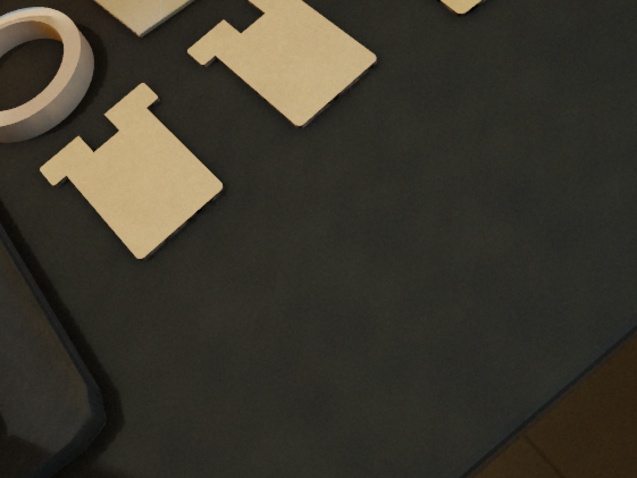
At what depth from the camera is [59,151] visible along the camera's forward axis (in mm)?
473

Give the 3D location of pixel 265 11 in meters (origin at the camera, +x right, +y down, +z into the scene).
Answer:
(-0.035, -0.147, 0.484)

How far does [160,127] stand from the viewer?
0.463 metres

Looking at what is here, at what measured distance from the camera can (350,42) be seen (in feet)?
1.502

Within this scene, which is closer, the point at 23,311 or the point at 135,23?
the point at 23,311

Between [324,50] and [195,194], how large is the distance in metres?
0.120

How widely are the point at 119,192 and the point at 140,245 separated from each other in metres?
0.041

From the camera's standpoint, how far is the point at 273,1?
1.597 feet

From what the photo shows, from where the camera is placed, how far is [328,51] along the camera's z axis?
459 mm

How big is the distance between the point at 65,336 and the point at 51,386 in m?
0.032

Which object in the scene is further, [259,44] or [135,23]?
[135,23]

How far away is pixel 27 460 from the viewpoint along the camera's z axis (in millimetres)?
370

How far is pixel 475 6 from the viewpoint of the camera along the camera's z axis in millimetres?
449

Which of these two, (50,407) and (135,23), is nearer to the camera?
(50,407)

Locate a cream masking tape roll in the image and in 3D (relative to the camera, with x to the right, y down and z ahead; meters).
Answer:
(72,70), at (-0.158, -0.108, 0.480)

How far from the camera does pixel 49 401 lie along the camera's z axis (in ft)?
1.250

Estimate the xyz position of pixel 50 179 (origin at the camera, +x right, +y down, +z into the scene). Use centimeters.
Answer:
(-16.7, -3.7, 46.5)

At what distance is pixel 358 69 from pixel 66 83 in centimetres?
18.6
